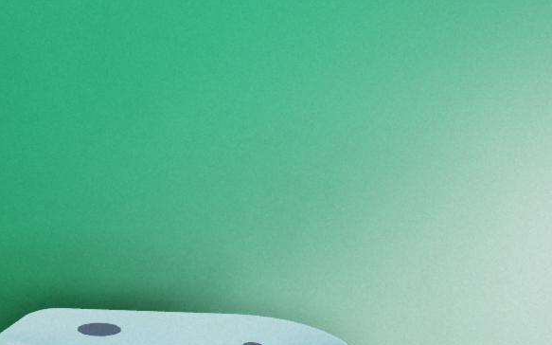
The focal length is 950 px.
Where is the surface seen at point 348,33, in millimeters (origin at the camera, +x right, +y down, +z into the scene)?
(9, -18, 121)

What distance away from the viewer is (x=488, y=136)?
0.124m

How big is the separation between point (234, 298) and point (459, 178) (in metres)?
0.032

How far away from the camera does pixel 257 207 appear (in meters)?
0.122

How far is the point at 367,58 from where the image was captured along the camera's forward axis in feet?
0.399

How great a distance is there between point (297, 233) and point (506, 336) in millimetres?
30

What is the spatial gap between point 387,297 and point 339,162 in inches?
0.72

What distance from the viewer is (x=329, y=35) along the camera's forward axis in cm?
12.1

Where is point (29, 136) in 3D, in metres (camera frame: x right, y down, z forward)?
(-0.031, -0.004, 0.119)

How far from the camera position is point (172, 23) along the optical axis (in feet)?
0.391

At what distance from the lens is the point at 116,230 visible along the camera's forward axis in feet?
0.395

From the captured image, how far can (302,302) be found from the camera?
123mm

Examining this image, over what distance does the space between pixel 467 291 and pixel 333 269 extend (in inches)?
0.68

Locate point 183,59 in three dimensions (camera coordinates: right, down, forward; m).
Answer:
(-0.012, -0.014, 0.120)

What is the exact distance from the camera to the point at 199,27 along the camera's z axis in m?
0.120

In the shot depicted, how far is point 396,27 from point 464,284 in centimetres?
3.4

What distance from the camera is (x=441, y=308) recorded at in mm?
125

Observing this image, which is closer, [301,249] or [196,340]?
[196,340]
